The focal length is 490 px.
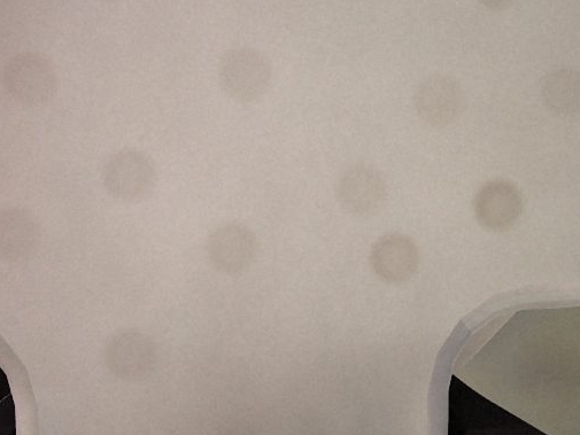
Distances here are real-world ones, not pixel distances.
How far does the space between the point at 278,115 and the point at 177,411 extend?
41 millimetres

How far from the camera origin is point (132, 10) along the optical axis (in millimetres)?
62

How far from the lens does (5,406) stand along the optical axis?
0.07m

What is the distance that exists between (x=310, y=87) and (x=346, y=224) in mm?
18

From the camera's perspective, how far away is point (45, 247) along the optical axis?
0.06 meters

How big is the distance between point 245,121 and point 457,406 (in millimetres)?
52

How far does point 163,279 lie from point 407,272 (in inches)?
1.25

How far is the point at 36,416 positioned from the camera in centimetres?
6.1

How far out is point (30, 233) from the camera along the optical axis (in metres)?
0.06

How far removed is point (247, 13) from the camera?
0.207 ft

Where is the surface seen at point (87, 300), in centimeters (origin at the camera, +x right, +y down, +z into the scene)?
(-2.6, 1.1, 6.1)

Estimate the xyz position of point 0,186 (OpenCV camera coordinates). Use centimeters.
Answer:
(-3.6, -0.4, 6.0)

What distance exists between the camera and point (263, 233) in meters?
0.06

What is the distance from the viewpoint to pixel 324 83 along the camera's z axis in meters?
0.06

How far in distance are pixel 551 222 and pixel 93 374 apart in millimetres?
64

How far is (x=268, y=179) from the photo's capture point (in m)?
0.06

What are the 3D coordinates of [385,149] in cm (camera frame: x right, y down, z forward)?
(1.2, -0.9, 6.5)
